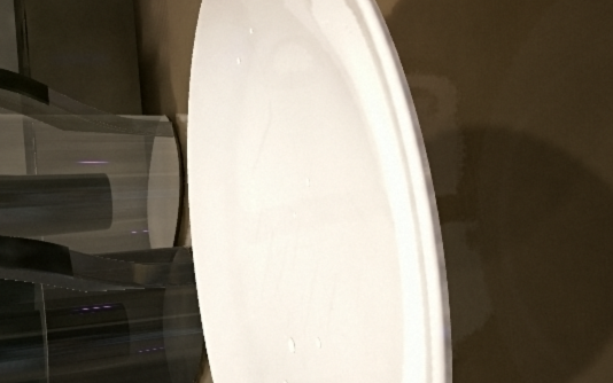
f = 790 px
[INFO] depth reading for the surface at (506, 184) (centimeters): 24.9
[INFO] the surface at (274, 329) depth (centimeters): 27.0
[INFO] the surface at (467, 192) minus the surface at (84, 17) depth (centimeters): -48.0
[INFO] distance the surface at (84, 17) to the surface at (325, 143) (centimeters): 59.7
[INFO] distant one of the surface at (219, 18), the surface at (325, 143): surface at (219, 18)
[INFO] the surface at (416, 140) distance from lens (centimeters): 14.5
